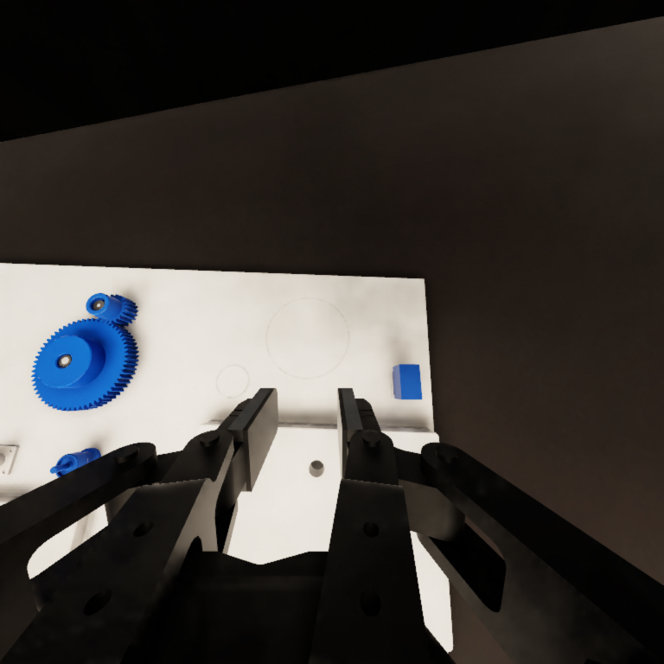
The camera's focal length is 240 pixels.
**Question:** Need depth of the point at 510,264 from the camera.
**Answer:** It's roughly 20.0 centimeters from the lens.

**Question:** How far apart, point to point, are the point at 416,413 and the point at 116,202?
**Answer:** They're about 30.7 centimeters apart.

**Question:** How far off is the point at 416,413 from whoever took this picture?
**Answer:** Its depth is about 16.4 centimeters.

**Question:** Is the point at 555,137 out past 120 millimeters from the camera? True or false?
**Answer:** true

